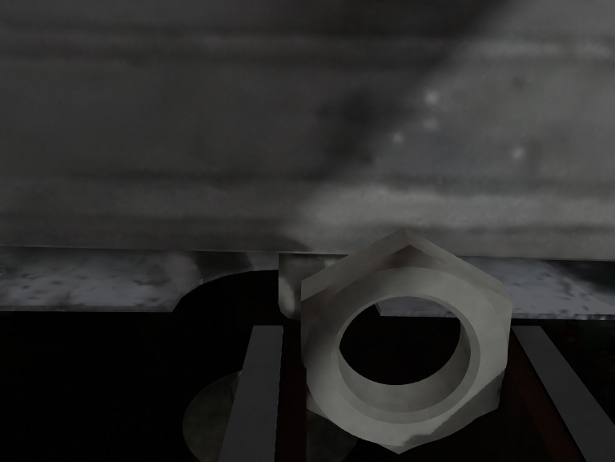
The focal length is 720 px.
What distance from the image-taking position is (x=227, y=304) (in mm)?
280

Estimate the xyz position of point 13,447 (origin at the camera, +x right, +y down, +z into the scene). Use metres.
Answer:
(-0.083, 0.061, 0.203)

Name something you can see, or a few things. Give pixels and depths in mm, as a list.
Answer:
- hexagonal nut (420,418): 86 mm

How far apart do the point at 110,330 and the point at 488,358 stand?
0.20 m

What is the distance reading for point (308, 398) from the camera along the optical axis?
8.5cm

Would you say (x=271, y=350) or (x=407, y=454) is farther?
(x=407, y=454)

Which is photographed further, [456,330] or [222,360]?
[456,330]

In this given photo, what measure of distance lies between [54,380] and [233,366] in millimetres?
58

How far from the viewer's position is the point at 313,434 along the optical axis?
20.1 centimetres

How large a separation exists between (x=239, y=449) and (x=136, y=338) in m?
0.20

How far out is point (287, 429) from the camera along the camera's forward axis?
7.2 cm

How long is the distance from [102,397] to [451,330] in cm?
12.5

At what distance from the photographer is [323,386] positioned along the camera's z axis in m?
0.08

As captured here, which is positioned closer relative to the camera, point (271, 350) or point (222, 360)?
point (271, 350)

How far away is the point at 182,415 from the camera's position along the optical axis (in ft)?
0.71

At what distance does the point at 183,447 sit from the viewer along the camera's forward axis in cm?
20.5

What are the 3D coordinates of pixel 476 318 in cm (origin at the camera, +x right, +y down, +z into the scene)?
(1.9, 1.0, 8.1)

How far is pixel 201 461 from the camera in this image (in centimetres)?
19.5
